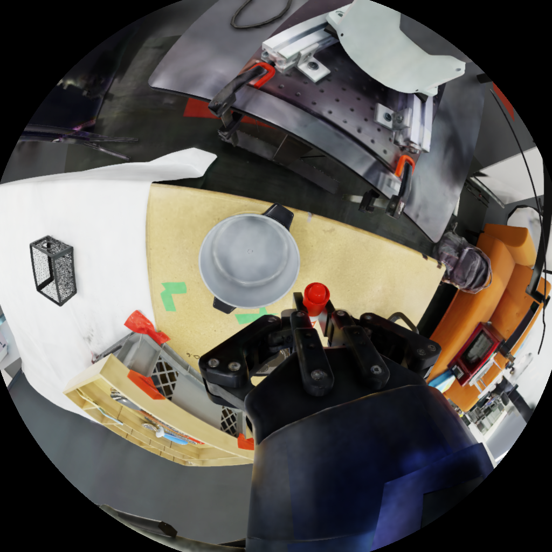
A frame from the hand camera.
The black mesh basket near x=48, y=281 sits 0.244 m from the camera.
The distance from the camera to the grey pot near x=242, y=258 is 0.293 m.
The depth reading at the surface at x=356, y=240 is 0.301 m.
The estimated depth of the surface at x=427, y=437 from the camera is 0.022 m.
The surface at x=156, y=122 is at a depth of 0.691 m.
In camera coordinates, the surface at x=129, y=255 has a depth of 0.264 m.
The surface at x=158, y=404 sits 0.244 m from the camera.
